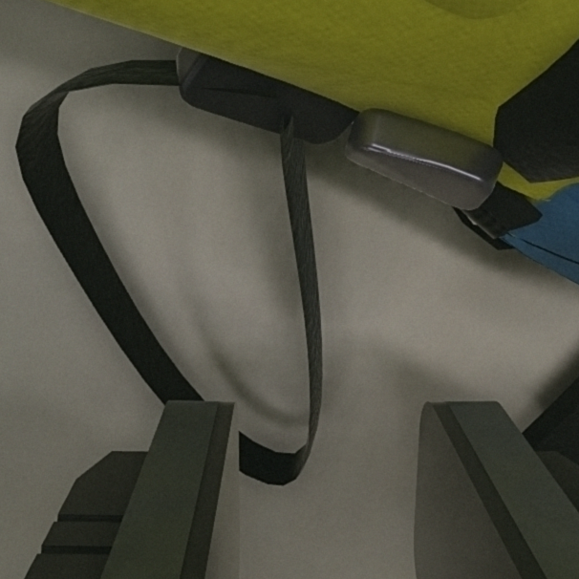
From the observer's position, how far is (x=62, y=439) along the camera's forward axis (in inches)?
4.35

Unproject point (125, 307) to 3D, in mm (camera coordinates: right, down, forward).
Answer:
(-19, 2, 87)

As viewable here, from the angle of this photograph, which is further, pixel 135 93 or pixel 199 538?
pixel 135 93

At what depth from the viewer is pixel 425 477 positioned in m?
0.07

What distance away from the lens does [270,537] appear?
119 mm

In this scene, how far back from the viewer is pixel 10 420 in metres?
0.11

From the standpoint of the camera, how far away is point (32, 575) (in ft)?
0.18

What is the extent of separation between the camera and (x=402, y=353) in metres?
0.10

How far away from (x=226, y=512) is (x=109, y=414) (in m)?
0.05

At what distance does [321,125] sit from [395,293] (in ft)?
0.15

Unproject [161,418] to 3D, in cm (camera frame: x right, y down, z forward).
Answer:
(-1.2, 1.2, 6.9)

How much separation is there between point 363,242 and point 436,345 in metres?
0.02

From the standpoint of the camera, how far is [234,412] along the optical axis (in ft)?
0.24

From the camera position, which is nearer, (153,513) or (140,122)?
(153,513)

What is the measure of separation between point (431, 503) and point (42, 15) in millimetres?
68

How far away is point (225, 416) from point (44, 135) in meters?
0.03

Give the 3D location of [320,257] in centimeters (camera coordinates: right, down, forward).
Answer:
(0.4, -0.4, 9.8)

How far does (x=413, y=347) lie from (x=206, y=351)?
0.03 metres

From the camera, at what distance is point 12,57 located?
87 mm

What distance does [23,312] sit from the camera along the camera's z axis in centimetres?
10.1

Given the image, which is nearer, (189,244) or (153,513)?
(153,513)
